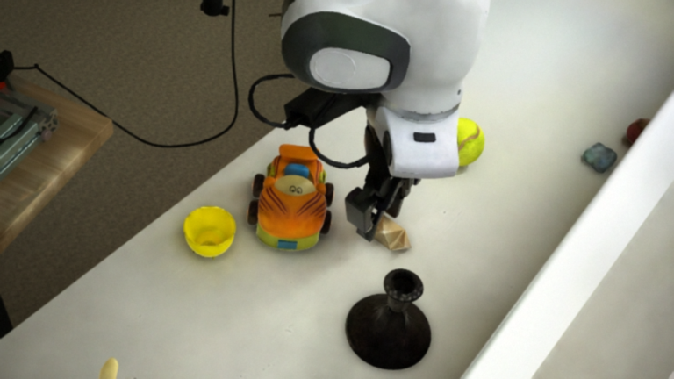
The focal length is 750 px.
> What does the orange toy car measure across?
Around 9.7cm
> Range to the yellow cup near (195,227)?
Around 87.5cm
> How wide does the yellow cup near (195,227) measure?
Around 5.9cm
